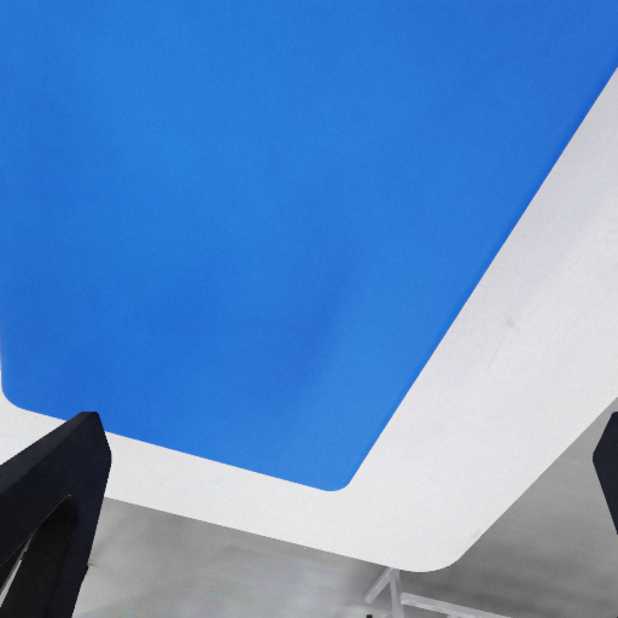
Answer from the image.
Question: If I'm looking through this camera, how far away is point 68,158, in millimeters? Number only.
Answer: 172

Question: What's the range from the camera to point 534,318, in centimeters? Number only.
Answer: 29.3

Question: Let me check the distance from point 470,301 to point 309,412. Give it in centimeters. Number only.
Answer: 12.3

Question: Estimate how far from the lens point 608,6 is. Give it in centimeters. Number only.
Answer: 13.9

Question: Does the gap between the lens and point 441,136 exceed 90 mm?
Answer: yes

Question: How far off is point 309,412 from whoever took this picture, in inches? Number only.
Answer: 9.2

